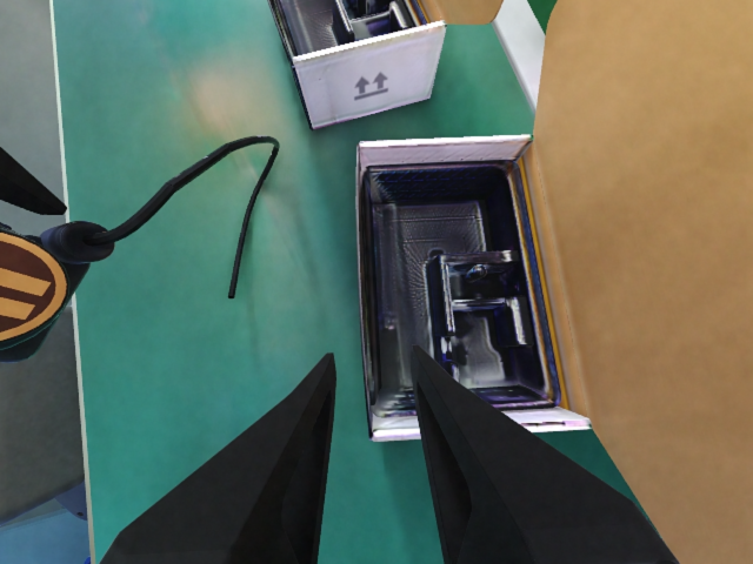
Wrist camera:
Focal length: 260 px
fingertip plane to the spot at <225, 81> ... 0.223 m.
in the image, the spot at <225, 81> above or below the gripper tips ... Above.
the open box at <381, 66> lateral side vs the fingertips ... Right.
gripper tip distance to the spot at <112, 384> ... 0.211 m.
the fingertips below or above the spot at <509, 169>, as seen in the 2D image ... Below.
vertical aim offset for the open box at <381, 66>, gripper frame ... Up 0.138 m.
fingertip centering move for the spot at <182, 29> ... Left 0.181 m and up 0.187 m.
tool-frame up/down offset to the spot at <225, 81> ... Up 0.139 m.
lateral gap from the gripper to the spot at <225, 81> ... Left 0.134 m.
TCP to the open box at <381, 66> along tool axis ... 0.166 m.
